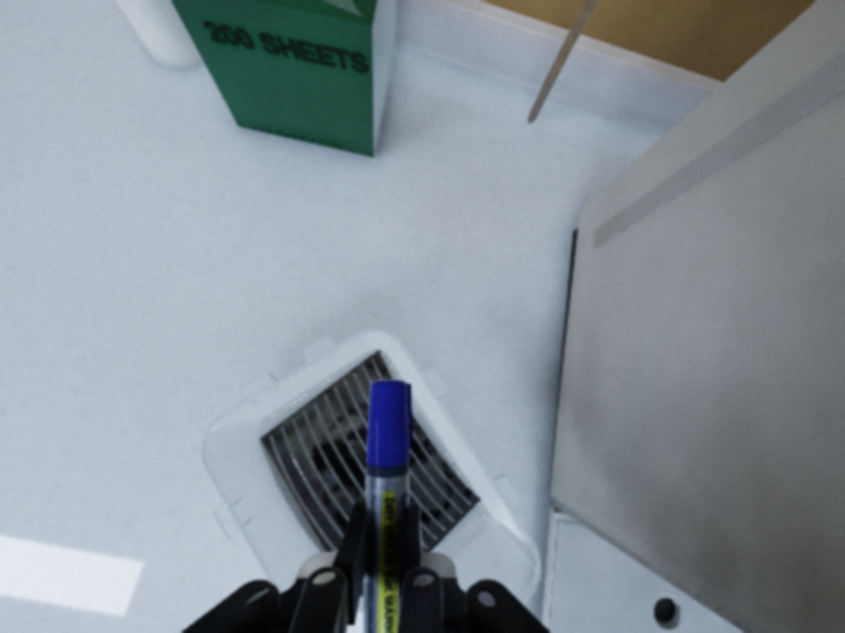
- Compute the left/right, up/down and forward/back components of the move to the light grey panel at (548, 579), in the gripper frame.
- Right: 0.102 metres / down: 0.096 metres / forward: 0.080 metres
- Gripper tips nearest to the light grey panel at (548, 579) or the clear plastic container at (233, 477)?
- The clear plastic container
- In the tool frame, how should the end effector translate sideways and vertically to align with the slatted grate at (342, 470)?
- Left: 0.043 metres / down: 0.027 metres
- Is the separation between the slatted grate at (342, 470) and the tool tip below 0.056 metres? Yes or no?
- No
